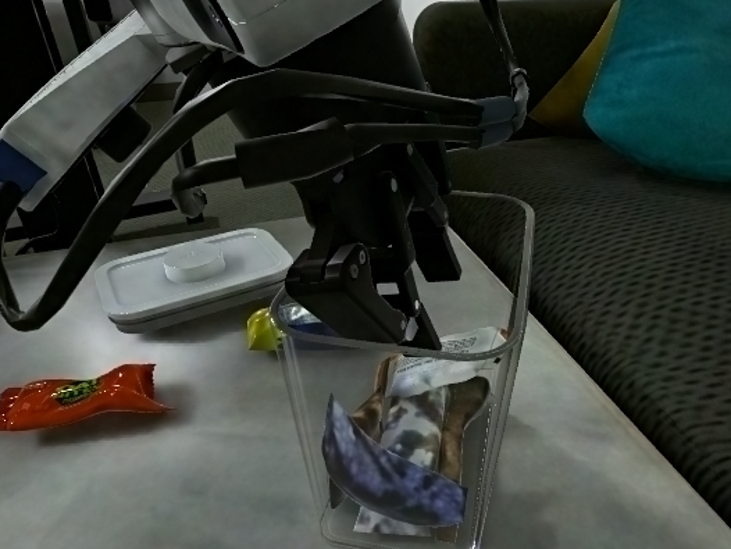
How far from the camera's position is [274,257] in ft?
1.74

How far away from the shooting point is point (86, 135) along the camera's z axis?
0.20m

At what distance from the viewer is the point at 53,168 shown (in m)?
0.20

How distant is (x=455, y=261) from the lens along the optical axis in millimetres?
317

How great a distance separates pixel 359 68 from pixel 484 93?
884 mm

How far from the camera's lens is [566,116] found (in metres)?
0.97

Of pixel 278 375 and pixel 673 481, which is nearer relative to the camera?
pixel 673 481

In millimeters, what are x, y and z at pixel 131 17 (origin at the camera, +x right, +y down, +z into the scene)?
(-90, -99, 234)

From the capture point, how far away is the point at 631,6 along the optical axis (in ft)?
2.56

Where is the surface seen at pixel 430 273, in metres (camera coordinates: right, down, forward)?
(0.038, 0.000, 0.326)

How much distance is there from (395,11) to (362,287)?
9.7cm

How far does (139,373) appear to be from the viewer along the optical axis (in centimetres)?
40.6

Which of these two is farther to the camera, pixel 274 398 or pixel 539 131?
pixel 539 131

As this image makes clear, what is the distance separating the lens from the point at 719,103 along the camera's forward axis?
2.346 feet

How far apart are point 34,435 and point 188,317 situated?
0.14m

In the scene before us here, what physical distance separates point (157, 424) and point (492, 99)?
1.045ft

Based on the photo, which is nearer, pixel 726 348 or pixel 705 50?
pixel 726 348

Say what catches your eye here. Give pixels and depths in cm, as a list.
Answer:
- white container lid [242, 256]: 53.7 cm
- orange packet [118, 385]: 38.4 cm
